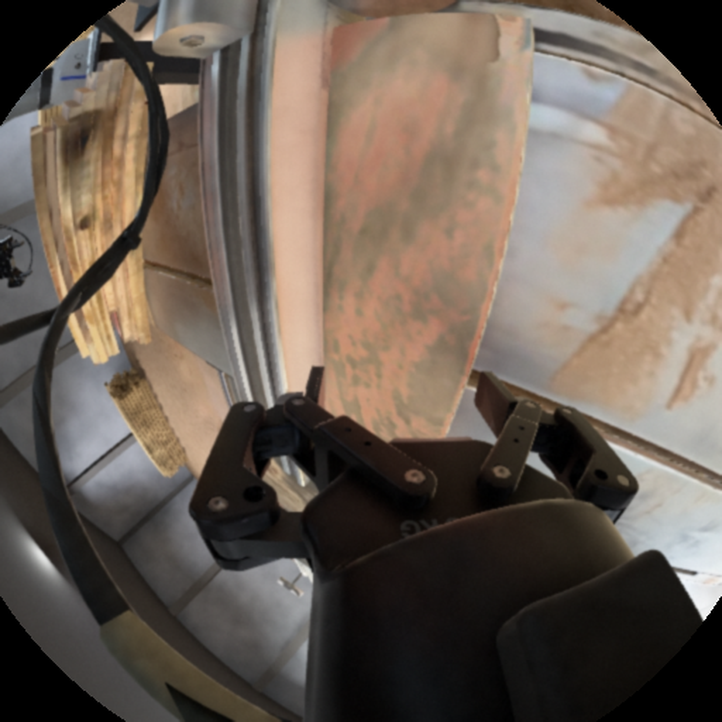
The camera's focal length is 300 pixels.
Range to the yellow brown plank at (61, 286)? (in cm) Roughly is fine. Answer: 26 centimeters
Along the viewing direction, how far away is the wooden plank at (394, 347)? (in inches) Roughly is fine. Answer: 7 inches
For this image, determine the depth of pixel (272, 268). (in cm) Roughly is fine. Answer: 14 centimeters
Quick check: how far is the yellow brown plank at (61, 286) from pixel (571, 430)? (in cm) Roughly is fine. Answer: 56 centimeters
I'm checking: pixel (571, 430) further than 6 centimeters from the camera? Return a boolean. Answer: True
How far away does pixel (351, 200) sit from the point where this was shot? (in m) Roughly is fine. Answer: 0.14 meters
